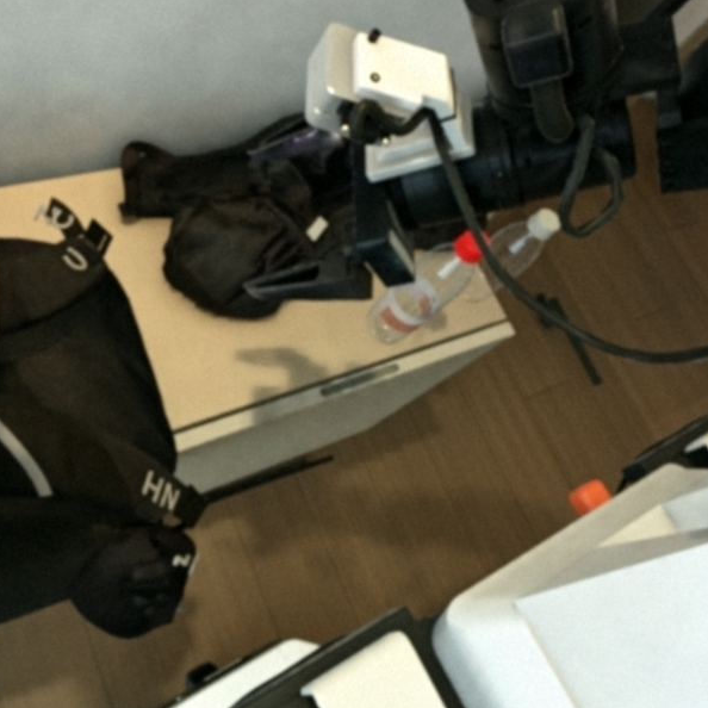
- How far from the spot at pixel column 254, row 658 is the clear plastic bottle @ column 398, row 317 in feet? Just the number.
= 2.0
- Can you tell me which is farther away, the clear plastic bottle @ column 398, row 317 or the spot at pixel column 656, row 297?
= spot at pixel column 656, row 297
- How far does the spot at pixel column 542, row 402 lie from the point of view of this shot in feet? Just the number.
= 6.1
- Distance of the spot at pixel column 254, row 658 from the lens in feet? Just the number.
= 3.6
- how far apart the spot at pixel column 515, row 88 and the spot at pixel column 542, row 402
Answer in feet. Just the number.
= 5.3
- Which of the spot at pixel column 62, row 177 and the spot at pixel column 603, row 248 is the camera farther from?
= spot at pixel column 603, row 248
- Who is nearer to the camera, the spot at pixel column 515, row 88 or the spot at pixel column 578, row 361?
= spot at pixel column 515, row 88
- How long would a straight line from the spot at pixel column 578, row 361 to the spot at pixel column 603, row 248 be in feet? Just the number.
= 1.4
